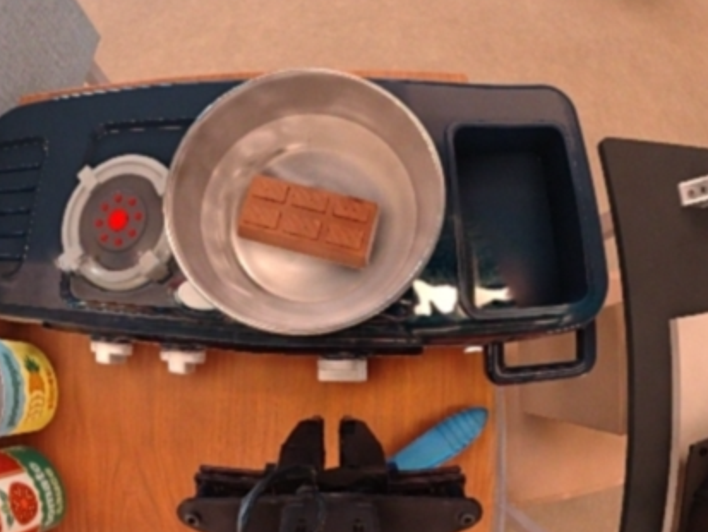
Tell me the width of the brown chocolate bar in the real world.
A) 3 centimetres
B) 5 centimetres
A
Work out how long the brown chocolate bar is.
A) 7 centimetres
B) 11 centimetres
A
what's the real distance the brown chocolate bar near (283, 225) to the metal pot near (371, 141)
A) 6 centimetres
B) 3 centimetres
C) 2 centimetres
A
